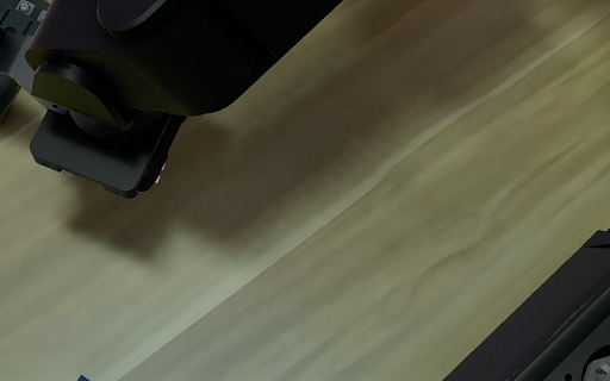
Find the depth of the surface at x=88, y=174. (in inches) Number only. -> 35.8
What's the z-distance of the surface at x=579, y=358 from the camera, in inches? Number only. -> 18.8
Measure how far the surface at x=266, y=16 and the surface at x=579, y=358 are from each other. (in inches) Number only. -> 14.1
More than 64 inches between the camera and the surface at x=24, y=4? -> No.
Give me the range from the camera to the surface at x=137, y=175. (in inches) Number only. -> 35.8
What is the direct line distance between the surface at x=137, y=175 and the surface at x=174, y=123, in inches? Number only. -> 1.9
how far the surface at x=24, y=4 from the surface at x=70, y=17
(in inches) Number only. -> 10.6
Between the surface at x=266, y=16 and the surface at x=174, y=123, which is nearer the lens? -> surface at x=266, y=16
